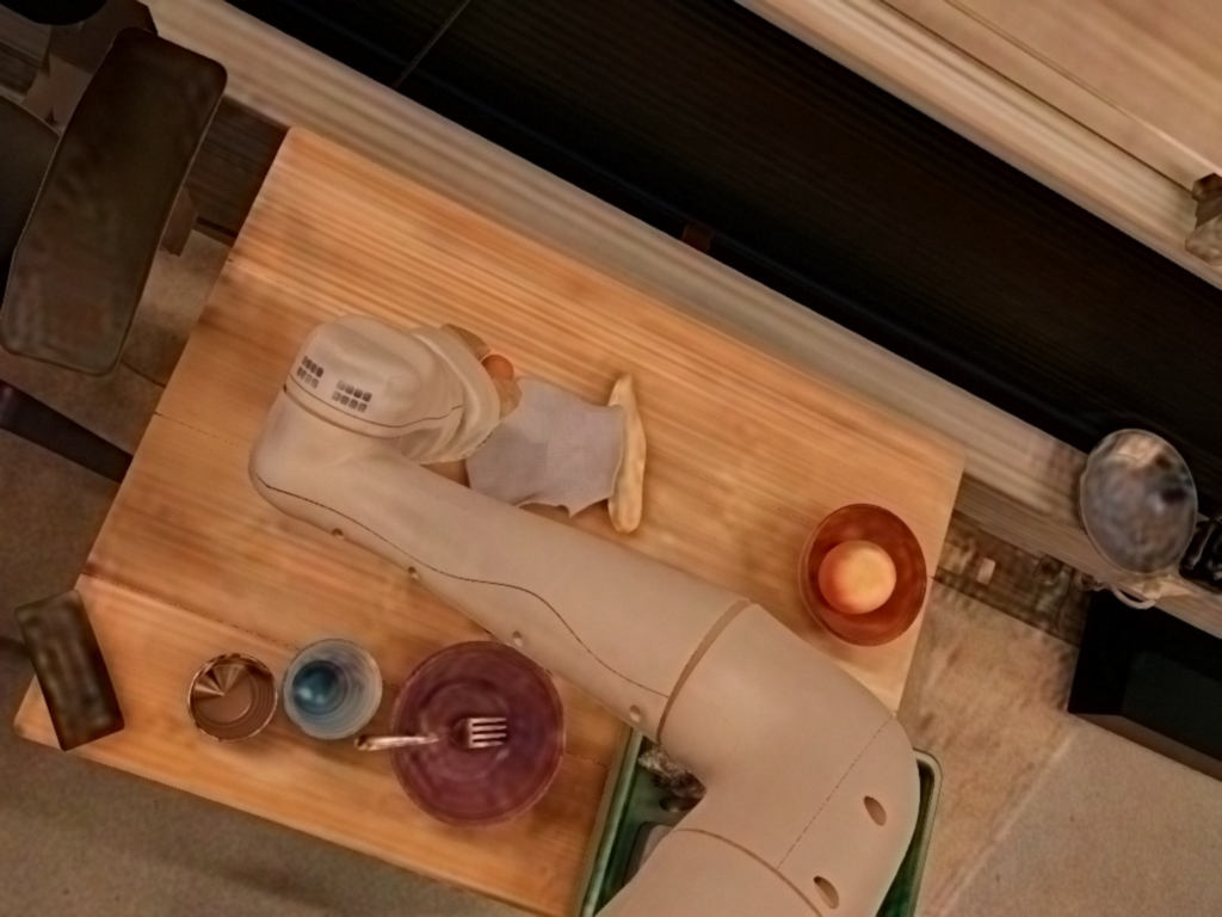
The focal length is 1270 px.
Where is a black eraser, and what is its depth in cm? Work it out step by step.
Position in the image: (94, 705)
Edges: (46, 598), (94, 740)
Span in the image = sqrt((94 - 46)**2 + (740 - 598)**2) = 150 px
Real span ~ 12.1 cm
Distance = focal length * real span / span in the image = 1270 * 12.1 / 150 = 102.4 cm
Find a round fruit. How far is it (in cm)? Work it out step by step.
Position in the image: (857, 585)
Edges: (830, 604), (883, 550)
Span in the image = sqrt((883 - 830)**2 + (604 - 550)**2) = 76 px
Real span ~ 7.7 cm
Distance = focal length * real span / span in the image = 1270 * 7.7 / 76 = 128.7 cm
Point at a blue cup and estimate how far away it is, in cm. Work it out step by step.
Position in the image: (349, 699)
Edges: (281, 688), (381, 688)
Span in the image = 381 - 281 = 100 px
Real span ~ 8.2 cm
Distance = focal length * real span / span in the image = 1270 * 8.2 / 100 = 104.1 cm
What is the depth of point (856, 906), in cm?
57.0
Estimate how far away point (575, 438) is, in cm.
122.4
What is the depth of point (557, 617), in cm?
67.7
